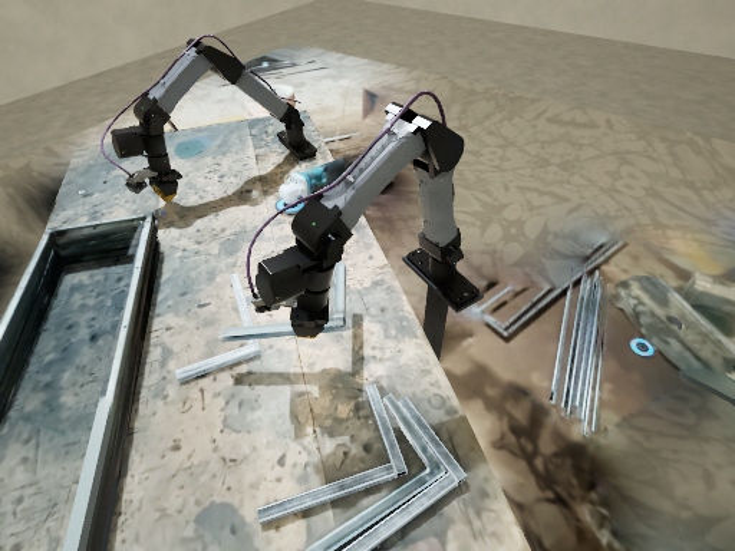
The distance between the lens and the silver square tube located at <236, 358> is 86.8 cm.
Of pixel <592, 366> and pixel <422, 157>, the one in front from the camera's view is pixel <422, 157>.
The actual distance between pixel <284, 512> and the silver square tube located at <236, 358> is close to 32.4 cm.
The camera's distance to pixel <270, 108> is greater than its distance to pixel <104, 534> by 67.5 cm.
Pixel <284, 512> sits 66.0 cm from the camera.
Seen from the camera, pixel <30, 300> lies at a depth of 92.3 cm.
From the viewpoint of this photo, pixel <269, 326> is 81.9 cm away.
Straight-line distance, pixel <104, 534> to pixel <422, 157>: 78.4 cm.
